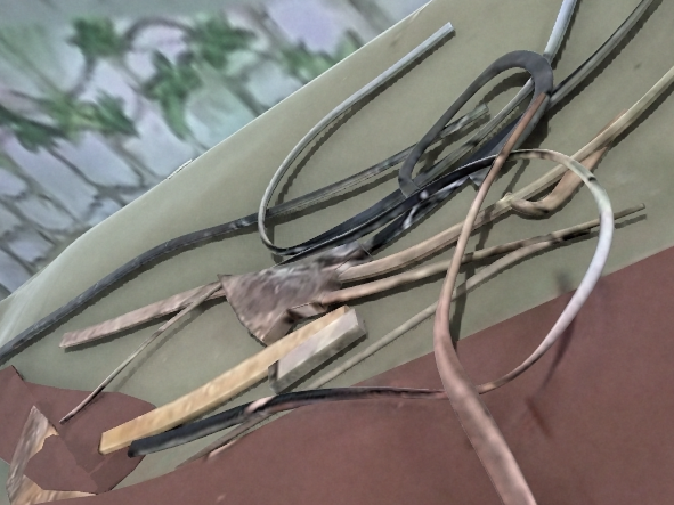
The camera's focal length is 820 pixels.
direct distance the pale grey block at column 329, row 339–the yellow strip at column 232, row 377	1.7 inches.
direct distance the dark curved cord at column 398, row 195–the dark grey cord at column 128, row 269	5.5 inches.
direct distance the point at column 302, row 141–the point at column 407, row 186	2.9 inches.
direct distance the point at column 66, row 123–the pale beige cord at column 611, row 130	13.8 inches.
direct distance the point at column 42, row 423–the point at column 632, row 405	9.5 inches.
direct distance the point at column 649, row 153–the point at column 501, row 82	2.9 inches.
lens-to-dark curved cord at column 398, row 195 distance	9.6 inches.
